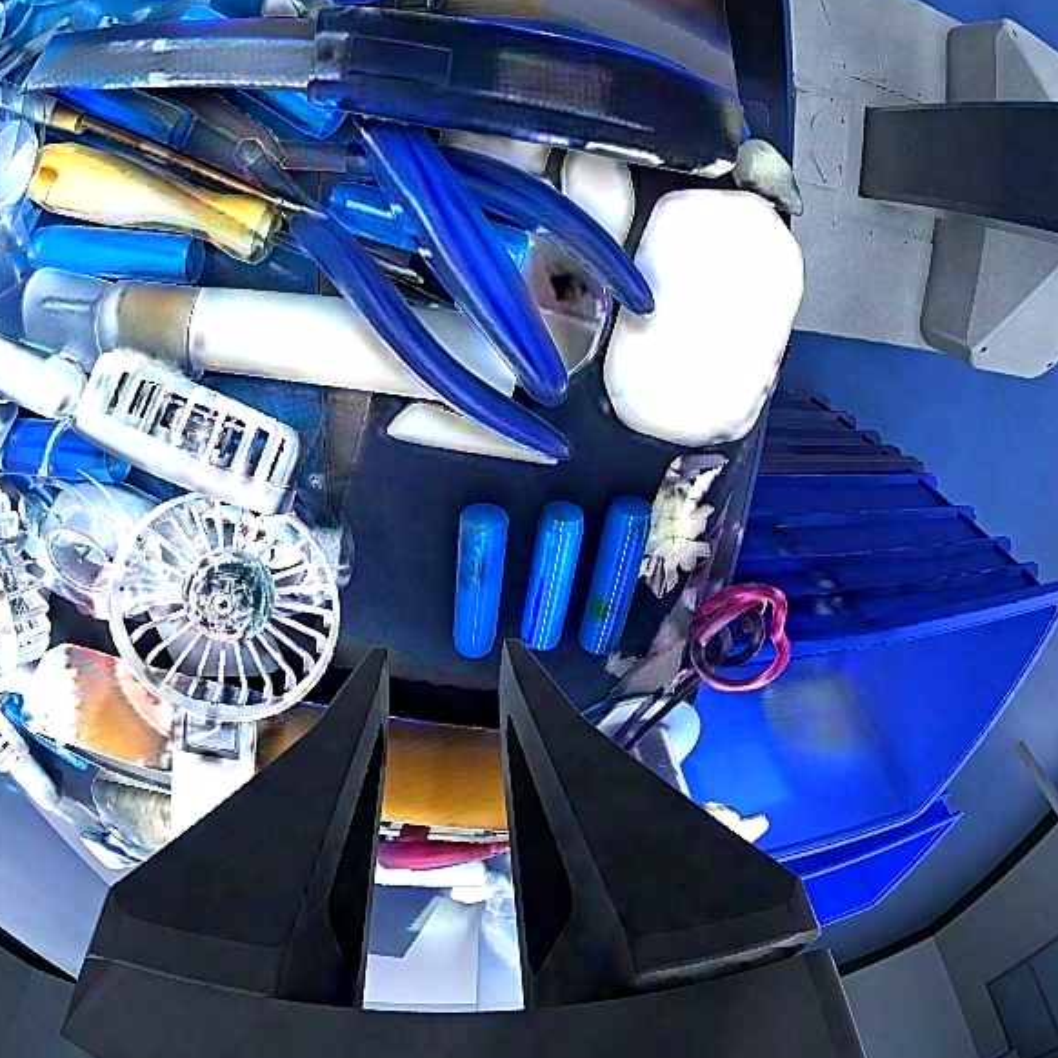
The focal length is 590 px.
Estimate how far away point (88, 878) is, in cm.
35.4
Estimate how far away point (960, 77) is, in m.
0.469
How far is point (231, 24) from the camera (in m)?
0.107
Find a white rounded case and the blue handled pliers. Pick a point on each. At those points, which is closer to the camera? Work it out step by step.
White rounded case: at (669, 386), depth ≈ 15.7 cm
Blue handled pliers: at (473, 244), depth ≈ 12.8 cm
Depths: 12.8 < 15.7
Answer: blue handled pliers
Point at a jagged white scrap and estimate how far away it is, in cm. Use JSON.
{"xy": [675, 508], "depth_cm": 17.8}
